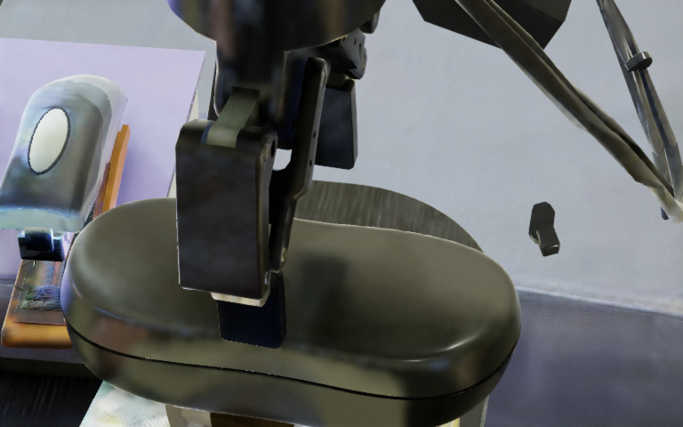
The spot at (640, 274) appears at a camera distance of five feet.
distance from the spot at (640, 274) to the spot at (161, 386) is roughly two feet
The 3D distance between the spot at (583, 30) and the spot at (143, 4) comes to one foot.
